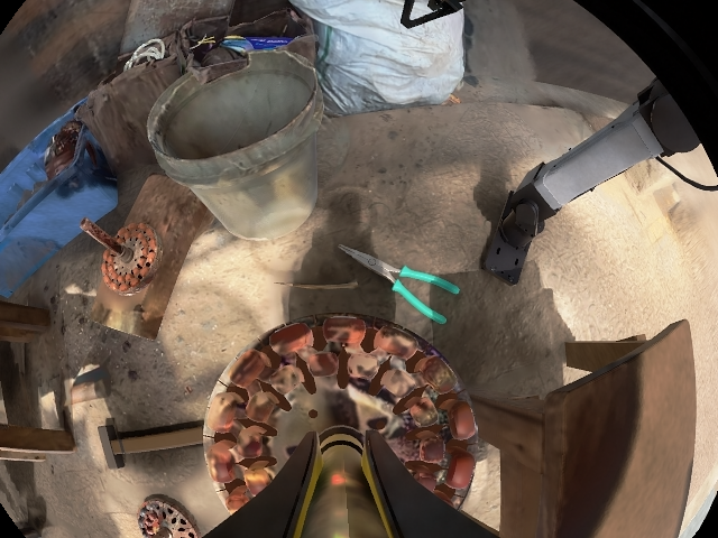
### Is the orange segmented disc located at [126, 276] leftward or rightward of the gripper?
left

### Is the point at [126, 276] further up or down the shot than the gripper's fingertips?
up

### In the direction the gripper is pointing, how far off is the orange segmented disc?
297 millimeters

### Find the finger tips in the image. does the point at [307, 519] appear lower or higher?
lower

